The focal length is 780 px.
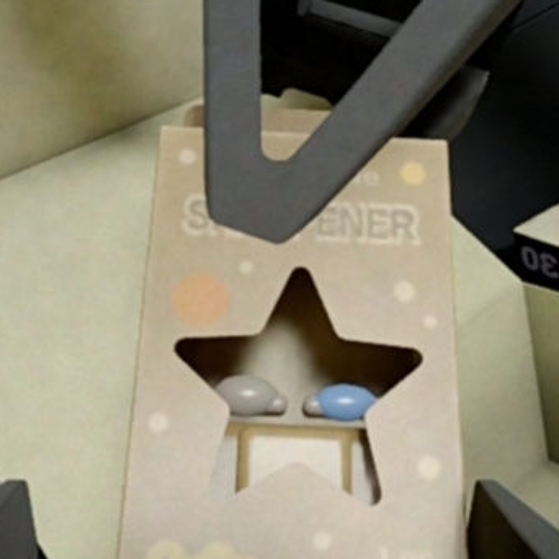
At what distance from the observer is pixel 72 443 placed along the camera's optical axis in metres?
0.263

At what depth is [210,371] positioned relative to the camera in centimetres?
15.3

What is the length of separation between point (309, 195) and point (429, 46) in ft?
0.107

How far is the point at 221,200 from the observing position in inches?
5.16

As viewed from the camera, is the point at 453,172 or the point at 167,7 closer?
the point at 167,7

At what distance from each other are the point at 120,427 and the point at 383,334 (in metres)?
0.165

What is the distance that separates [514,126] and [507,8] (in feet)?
1.229

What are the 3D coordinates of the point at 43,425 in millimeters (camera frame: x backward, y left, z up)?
(-264, 80, -49)

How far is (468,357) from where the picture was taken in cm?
31.7

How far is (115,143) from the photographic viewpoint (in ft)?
1.088

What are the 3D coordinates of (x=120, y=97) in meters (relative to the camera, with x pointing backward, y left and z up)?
(-0.319, 0.065, 0.074)

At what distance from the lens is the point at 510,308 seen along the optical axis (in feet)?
1.068

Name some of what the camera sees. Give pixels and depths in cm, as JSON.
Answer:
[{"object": "tan small box", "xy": [304, 352], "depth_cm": 15.5}]

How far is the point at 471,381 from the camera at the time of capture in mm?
322

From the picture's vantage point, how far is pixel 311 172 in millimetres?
132

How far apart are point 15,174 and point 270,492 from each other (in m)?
0.235
